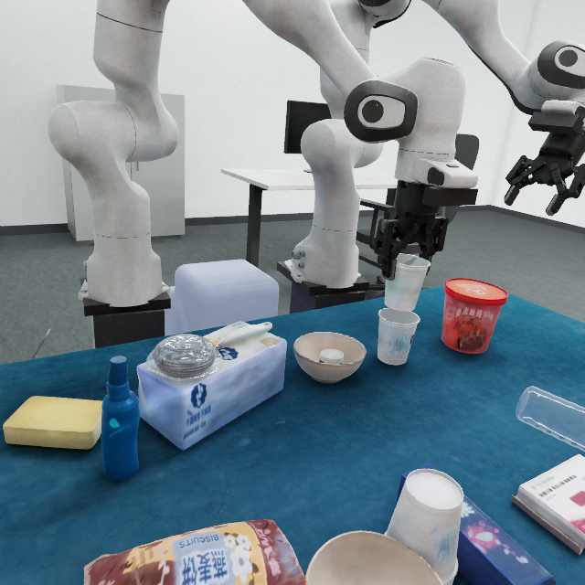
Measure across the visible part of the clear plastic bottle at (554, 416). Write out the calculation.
Real size ≈ 5.6 cm
Endpoints: (547, 434), (563, 398)
Size in the image = sqrt((563 - 547)^2 + (434 - 398)^2) = 39 px
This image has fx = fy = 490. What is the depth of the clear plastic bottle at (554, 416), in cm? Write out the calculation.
Depth = focal length * real size / size in the image = 490 * 5.6 / 39 = 70.4 cm
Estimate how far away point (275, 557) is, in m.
0.40
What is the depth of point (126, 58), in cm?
82.6
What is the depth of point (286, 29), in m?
0.75
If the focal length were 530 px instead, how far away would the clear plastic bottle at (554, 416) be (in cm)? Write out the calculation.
Depth = focal length * real size / size in the image = 530 * 5.6 / 39 = 76.1 cm
